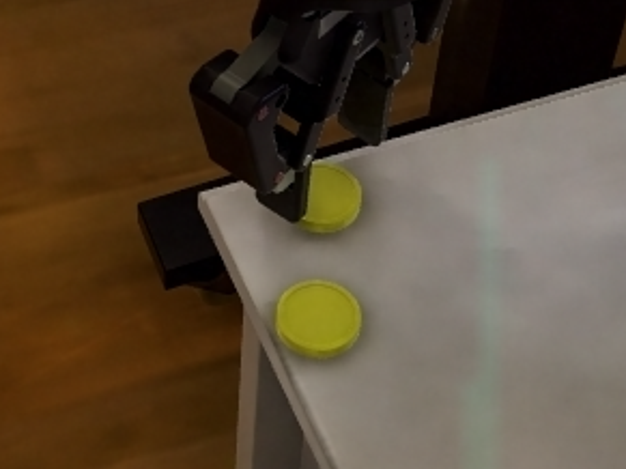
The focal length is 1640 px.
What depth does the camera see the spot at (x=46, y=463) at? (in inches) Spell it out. fifty-one inches
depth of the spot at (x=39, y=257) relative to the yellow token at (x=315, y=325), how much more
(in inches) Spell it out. thirty-one inches
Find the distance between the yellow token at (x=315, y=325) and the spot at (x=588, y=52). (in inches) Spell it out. twenty-seven inches
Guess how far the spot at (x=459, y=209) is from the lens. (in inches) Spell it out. twenty-seven inches
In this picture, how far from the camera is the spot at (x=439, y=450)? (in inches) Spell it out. twenty-four inches
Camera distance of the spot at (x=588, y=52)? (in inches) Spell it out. fifty inches
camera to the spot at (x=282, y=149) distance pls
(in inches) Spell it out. twenty-four inches
